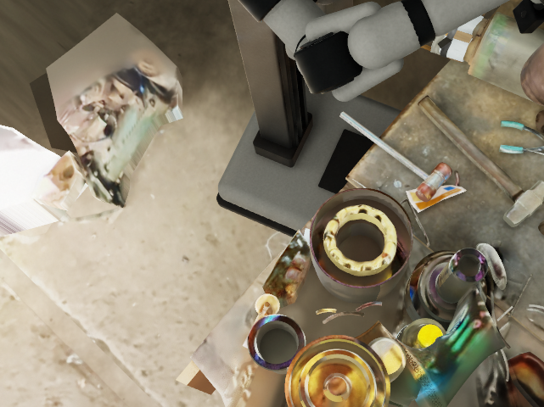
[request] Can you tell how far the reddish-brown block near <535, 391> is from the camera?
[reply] 1.43m
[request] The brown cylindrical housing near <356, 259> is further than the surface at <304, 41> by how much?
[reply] 0.33m
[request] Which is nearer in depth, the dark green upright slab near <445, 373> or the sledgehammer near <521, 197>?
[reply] the dark green upright slab
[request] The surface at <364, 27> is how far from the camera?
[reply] 1.00m
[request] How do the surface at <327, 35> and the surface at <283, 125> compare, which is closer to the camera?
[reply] the surface at <327, 35>
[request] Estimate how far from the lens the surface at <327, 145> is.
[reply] 2.39m
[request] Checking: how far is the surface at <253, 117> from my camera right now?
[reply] 2.45m
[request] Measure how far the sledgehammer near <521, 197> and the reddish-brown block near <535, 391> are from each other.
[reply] 0.37m
